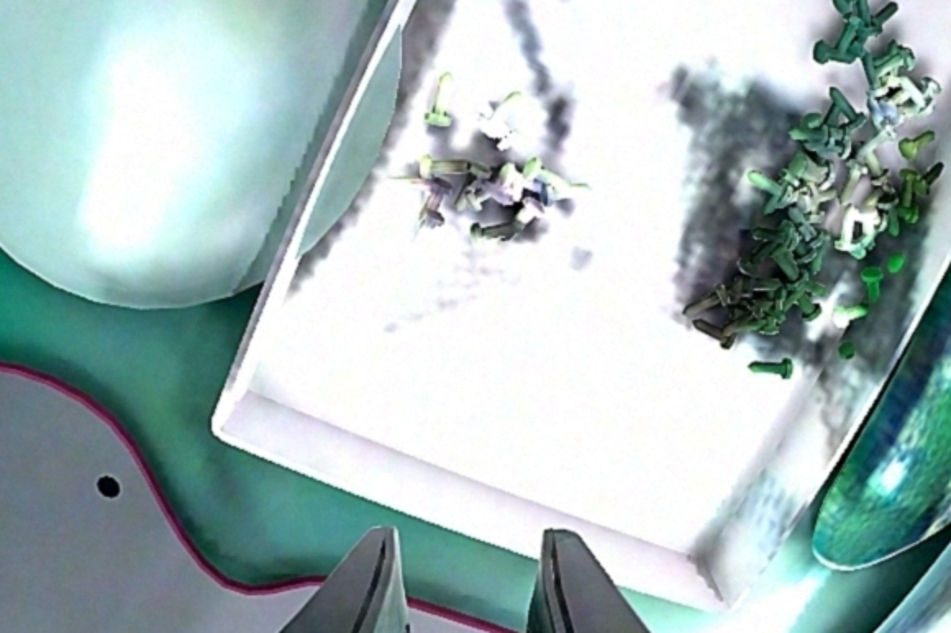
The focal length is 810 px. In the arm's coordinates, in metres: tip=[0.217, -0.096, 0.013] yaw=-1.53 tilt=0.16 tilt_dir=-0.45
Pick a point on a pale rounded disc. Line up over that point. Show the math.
Pale rounded disc: pixel (133, 84)
Going straight down, the gripper lands at: (445, 373)
Gap right in the image ≈ -0.051 m
Gap up in the image ≈ 0.058 m
Image right, in the arm's axes = (cos(yaw), sin(yaw)) = (cos(-1.53), sin(-1.53)) = (0.041, -0.999)
Image up, in the arm's axes = (-sin(yaw), cos(yaw)) = (0.999, 0.041)
Move = gap right × image right + gap up × image up = -0.051 × (0.041, -0.999) + 0.058 × (0.999, 0.041) = (0.056, 0.053) m
Target = tip + move = (0.217, -0.096) + (0.056, 0.053) = (0.273, -0.043) m
Distance to move = √(0.056² + 0.053²) = 0.077 m
Lined up before moving (within 0.02 m)? 0.077 ≥ 0.02, so no
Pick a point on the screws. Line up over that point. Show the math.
Screws: pixel (740, 317)
Going straight down, the gripper lands at: (445, 373)
Gap right in the image ≈ 0.058 m
Gap up in the image ≈ 0.012 m
Image right, in the arm's axes = (cos(yaw), sin(yaw)) = (cos(-1.53), sin(-1.53)) = (0.041, -0.999)
Image up, in the arm's axes = (-sin(yaw), cos(yaw)) = (0.999, 0.041)
Move = gap right × image right + gap up × image up = 0.058 × (0.041, -0.999) + 0.012 × (0.999, 0.041) = (0.014, -0.057) m
Target = tip + move = (0.217, -0.096) + (0.014, -0.057) = (0.231, -0.153) m
Distance to move = √(0.014² + (-0.057)²) = 0.059 m
Lined up before moving (within 0.02 m)? 0.059 ≥ 0.02, so no
